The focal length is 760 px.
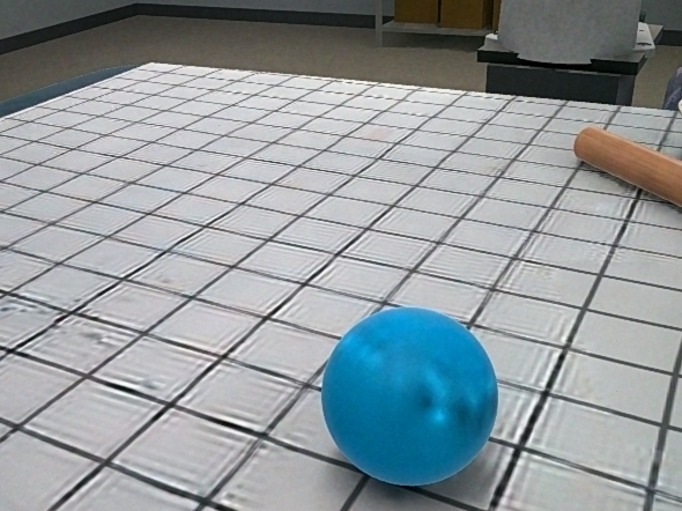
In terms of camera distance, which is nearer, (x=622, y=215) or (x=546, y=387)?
(x=546, y=387)

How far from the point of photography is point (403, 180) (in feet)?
1.778

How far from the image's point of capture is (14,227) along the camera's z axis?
0.490 m

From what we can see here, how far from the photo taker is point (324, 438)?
0.994 ft

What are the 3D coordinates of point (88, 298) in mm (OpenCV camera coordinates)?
(-135, 23, 406)

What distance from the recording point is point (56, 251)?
0.458m

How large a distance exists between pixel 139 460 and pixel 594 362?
20.1 centimetres

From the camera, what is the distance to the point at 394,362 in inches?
9.77

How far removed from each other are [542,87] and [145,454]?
2.151 ft

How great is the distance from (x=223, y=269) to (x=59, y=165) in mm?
232

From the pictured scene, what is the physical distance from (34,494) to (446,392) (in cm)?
15.8

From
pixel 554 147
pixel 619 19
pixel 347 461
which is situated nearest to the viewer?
pixel 347 461

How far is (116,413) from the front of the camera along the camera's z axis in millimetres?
321

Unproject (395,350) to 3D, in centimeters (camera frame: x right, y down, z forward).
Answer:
(1.8, 3.1, 25.0)

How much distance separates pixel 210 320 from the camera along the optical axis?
383 millimetres

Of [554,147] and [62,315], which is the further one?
[554,147]

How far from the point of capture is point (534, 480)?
280 millimetres
